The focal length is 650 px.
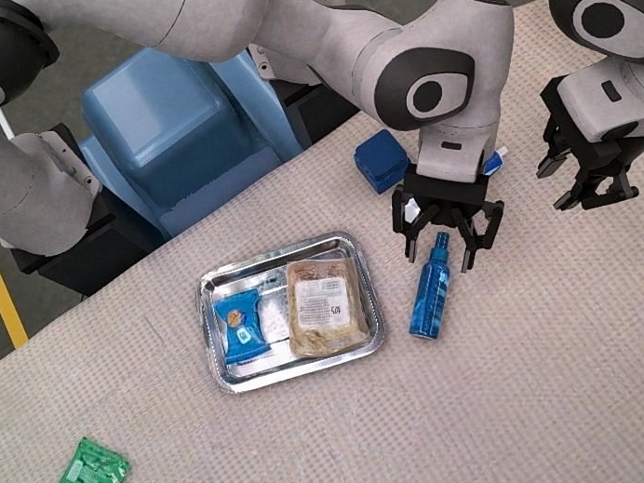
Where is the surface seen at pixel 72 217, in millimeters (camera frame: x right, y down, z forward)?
(-388, -37, 999)

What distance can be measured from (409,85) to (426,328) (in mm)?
368

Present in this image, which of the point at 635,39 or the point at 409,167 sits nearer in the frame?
the point at 635,39

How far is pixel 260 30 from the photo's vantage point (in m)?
0.639

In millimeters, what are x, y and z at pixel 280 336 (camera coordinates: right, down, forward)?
(-60, 138, 936)

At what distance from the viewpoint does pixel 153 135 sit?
1049 mm

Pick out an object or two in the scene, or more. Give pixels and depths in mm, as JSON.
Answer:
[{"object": "blue spray bottle", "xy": [430, 275], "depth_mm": 889}, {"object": "blue small snack bag", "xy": [250, 343], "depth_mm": 927}, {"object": "dark blue box", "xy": [379, 167], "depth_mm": 932}, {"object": "packaged food", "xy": [329, 313], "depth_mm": 891}]

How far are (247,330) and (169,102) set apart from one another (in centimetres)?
40.8

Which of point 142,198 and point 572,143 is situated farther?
point 142,198

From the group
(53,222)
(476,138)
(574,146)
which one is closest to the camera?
(574,146)

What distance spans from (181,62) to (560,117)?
68.5cm

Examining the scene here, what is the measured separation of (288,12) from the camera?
0.652m

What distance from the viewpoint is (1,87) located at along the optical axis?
481 mm

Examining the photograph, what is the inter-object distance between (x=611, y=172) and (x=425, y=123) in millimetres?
197

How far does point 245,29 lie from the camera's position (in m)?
0.523

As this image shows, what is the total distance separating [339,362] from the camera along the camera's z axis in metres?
0.897

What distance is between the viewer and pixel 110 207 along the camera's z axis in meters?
1.047

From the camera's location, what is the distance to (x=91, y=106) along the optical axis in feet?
3.577
